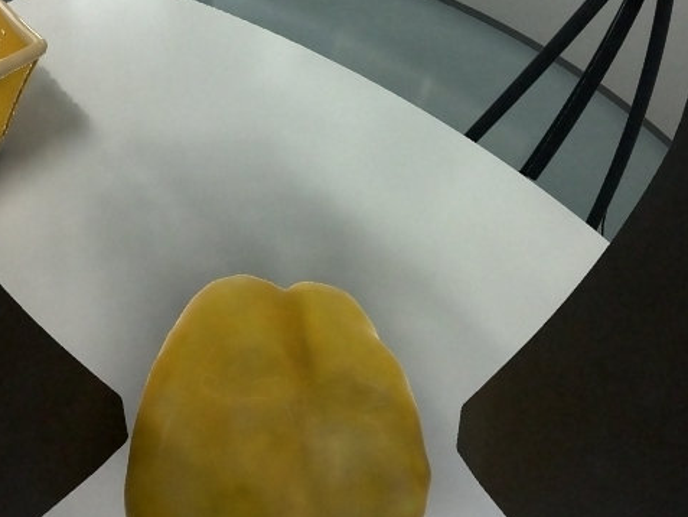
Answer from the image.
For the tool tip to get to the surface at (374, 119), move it 4 centimetres right, 12 centimetres up and 17 centimetres forward.
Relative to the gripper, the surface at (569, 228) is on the right.
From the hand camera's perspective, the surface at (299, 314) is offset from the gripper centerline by 2 centimetres up.
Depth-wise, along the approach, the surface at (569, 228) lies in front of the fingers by 14 centimetres.
